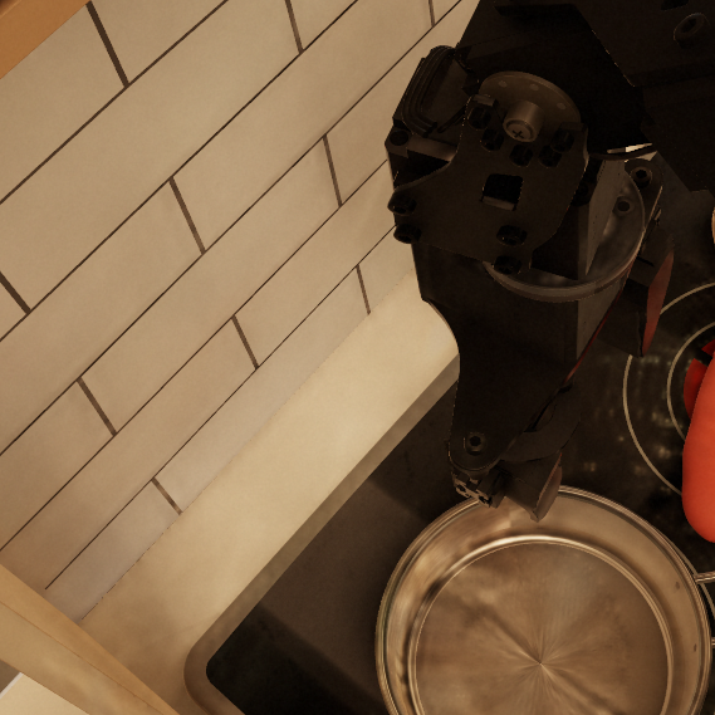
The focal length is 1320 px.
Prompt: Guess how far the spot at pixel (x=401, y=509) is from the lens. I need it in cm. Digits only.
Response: 44.3

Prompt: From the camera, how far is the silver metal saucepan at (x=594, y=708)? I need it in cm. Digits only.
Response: 40.4

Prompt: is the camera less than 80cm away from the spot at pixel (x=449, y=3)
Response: Yes

